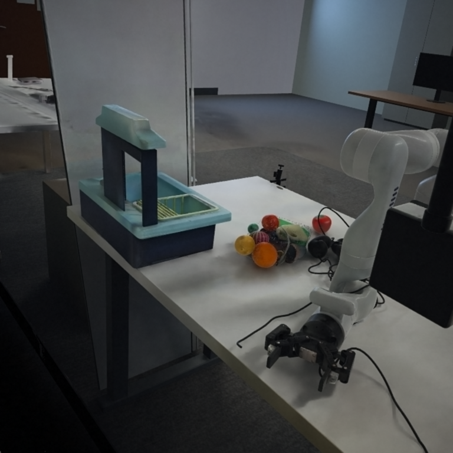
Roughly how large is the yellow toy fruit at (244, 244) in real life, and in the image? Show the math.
Physical size ~ 5.0 cm
Edges: (244, 234), (244, 255)
Size in the image = 255 - 234 = 21 px
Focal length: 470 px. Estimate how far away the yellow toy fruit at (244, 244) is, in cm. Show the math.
Distance = focal length * physical size / size in the image = 470 * 5.0 / 21 = 111.9 cm
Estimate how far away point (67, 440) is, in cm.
152.2
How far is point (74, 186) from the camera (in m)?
1.470
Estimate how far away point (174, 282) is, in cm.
105.9
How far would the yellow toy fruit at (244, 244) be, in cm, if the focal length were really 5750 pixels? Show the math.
Distance = focal length * physical size / size in the image = 5750 * 5.0 / 21 = 1369.0 cm
